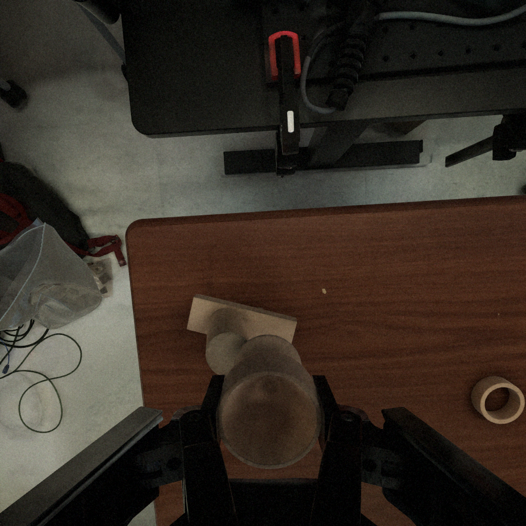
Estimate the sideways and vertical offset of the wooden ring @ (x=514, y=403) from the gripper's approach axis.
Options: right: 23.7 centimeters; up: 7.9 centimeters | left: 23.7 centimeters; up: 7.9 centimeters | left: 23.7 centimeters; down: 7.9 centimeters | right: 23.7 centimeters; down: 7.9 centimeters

right: 23.7 centimeters; down: 7.9 centimeters

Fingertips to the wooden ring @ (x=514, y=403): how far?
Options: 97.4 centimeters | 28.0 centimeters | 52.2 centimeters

28.0 centimeters

